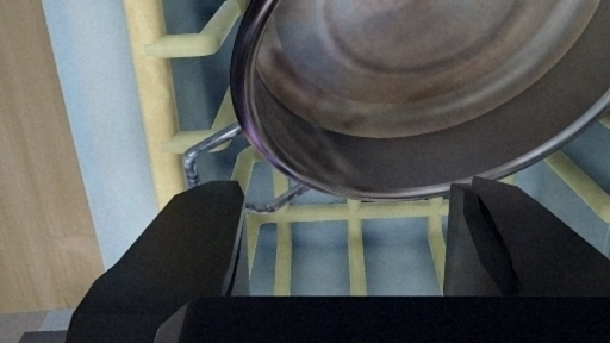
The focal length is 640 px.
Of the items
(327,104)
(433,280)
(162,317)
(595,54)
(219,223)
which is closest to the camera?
(162,317)

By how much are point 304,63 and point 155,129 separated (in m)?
0.044

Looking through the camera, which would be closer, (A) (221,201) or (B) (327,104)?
(A) (221,201)

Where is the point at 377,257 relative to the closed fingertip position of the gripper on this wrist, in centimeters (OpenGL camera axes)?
(1.9, -2.0, -12.3)

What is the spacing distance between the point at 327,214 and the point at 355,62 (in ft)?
0.228

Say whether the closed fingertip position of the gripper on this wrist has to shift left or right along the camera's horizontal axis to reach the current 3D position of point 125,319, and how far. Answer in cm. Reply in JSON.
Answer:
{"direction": "left", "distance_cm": 2.5}

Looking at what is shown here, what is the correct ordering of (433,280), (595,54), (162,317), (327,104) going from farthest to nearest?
(433,280)
(327,104)
(595,54)
(162,317)

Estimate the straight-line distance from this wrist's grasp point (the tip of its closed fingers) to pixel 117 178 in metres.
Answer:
0.086

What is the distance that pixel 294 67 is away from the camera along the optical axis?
0.572ft

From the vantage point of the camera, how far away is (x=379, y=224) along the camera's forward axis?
0.237 metres

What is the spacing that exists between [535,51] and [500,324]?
0.540 ft

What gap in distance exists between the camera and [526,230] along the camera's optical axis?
0.083 m

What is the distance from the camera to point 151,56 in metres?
0.149

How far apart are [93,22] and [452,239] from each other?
0.328 feet

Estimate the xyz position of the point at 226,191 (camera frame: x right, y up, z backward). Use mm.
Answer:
(-12, -3, -99)

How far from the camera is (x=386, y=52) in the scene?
175mm

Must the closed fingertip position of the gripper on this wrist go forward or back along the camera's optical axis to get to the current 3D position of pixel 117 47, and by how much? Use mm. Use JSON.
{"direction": "forward", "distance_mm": 48}

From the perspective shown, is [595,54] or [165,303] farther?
[595,54]

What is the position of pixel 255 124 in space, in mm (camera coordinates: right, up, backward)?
(-12, 11, -148)

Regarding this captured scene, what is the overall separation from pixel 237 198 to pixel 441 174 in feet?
0.330

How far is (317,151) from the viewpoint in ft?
0.576

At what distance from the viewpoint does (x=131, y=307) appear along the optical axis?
2.76 inches

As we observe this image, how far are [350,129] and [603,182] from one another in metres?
0.074

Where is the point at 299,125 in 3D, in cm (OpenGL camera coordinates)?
(-0.1, 1.3, -17.6)

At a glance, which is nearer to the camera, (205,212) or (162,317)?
(162,317)

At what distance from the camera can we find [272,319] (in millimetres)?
33

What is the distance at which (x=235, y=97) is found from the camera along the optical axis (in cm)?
14.1
